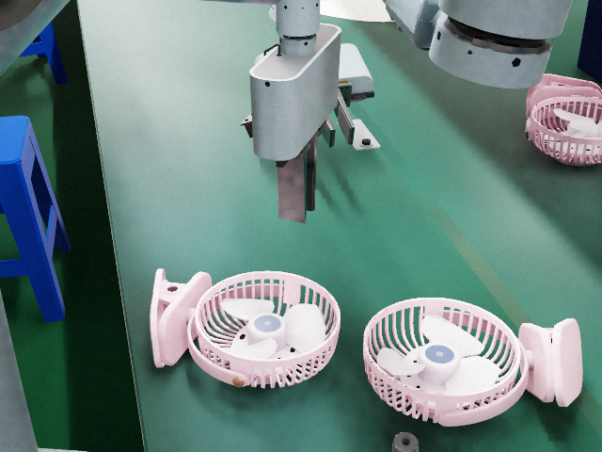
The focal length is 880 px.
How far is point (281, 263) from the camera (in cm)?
115.9
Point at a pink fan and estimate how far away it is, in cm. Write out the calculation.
Pixel: (268, 363)
Edges: (149, 326), (338, 331)
Size in the image = √((338 - 149)² + (331 - 326)²) = 189 px
Physical size ≈ 20.9 cm
Depth = focal length × physical size / size in the image = 880 × 20.9 / 189 = 97.3 cm
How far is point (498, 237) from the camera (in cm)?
119.5
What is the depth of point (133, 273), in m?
1.15
